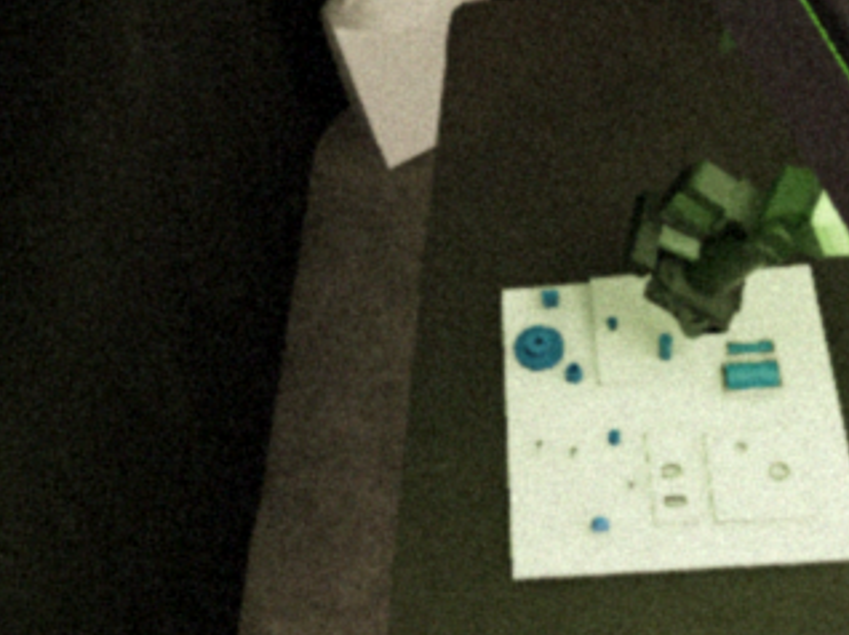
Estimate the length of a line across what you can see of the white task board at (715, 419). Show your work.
Real size ≈ 38.3 cm
Opposite edges: (507, 431), (840, 412)
Size in pixels = √((840 - 507)² + (431 - 412)²) = 334 px
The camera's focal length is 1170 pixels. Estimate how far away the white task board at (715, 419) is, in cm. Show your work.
Depth = focal length × real size / size in pixels = 1170 × 38.3 / 334 = 134.2 cm
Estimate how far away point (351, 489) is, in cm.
232.8
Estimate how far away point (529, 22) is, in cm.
175.6
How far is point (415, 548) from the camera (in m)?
1.33
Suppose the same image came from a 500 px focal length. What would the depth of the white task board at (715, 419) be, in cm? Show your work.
Depth = focal length × real size / size in pixels = 500 × 38.3 / 334 = 57.3 cm
